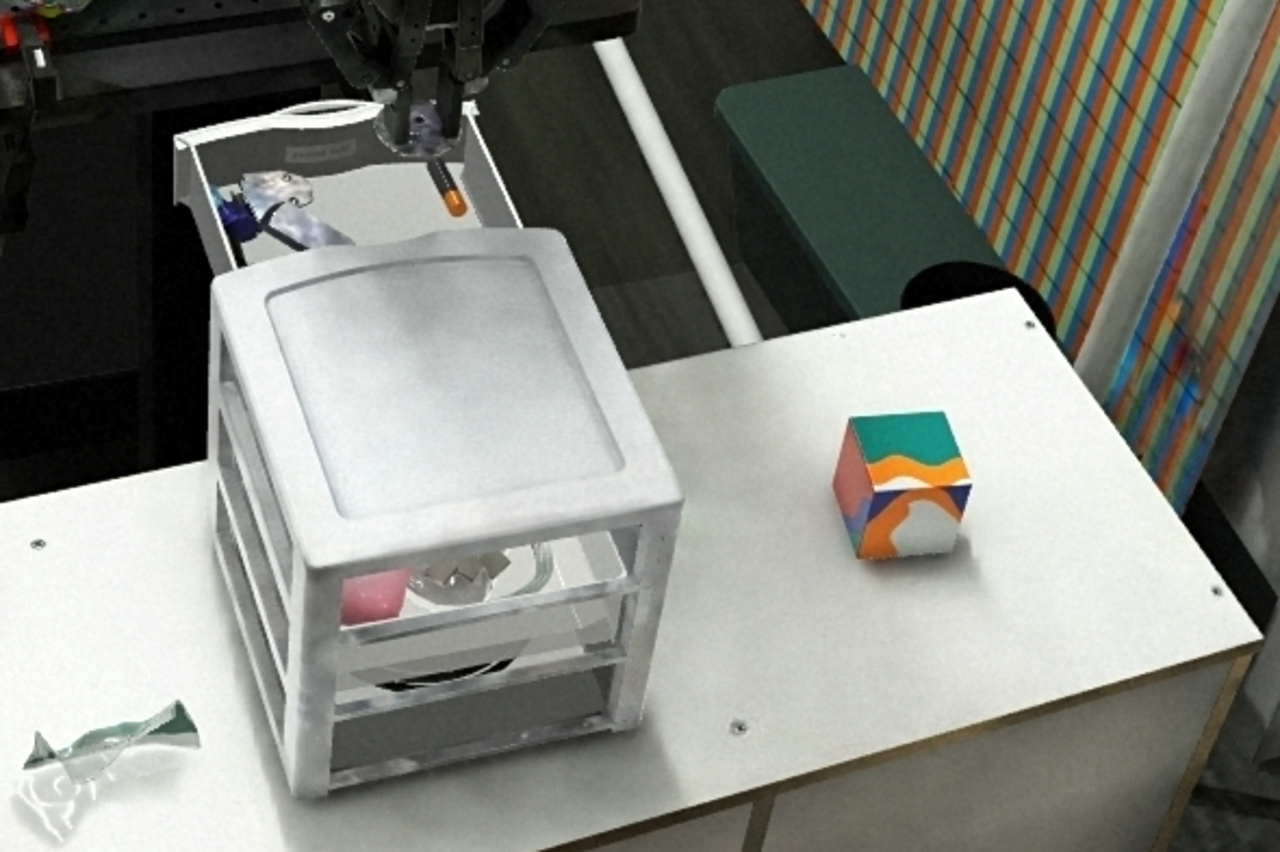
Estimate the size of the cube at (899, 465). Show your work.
Actual size ≈ 7.8 cm
Edge pixels: (895, 414), (907, 554)
Size in the image = √((907 - 895)² + (554 - 414)²) = 141 px
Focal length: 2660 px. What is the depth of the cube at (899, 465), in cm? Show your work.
Distance from the camera = focal length × actual size / size in the image = 2660 × 7.8 / 141 = 147.1 cm
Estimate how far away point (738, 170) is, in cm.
278.8
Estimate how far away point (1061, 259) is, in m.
2.57
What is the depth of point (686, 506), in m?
1.48
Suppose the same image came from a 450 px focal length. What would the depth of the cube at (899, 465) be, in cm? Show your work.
Distance from the camera = focal length × actual size / size in the image = 450 × 7.8 / 141 = 24.9 cm
